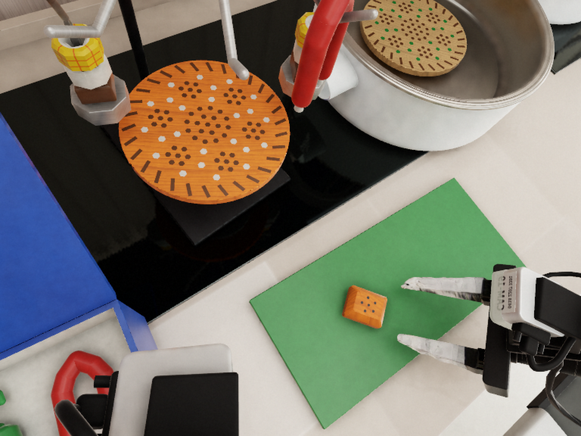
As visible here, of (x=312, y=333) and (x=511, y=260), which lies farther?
(x=511, y=260)

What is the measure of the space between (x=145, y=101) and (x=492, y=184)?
1.538 ft

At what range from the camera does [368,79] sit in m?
0.439

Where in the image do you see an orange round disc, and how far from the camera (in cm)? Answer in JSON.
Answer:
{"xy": [177, 140], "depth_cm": 35.2}

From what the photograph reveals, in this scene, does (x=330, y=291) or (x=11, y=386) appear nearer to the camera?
(x=11, y=386)

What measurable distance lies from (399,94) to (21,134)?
44.8cm

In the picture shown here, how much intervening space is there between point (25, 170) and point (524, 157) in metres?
0.619

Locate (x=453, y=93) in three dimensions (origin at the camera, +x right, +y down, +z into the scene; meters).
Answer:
(0.234, -0.178, 0.530)

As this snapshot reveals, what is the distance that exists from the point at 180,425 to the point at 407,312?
0.360 metres

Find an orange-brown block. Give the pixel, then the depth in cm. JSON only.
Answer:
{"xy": [360, 305], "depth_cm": 40.5}

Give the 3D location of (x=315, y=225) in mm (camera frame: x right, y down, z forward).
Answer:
(32, 10, 462)

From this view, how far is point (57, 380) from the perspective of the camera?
0.273 m

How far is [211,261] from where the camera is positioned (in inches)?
16.53

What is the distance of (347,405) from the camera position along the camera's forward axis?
1.255ft

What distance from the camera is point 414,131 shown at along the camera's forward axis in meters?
0.476

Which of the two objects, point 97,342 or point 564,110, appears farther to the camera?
point 564,110

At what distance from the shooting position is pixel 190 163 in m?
0.345

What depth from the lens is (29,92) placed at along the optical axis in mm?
461

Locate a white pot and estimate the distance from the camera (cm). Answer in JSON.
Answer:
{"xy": [379, 104], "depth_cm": 45.8}

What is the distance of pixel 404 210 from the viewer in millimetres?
482
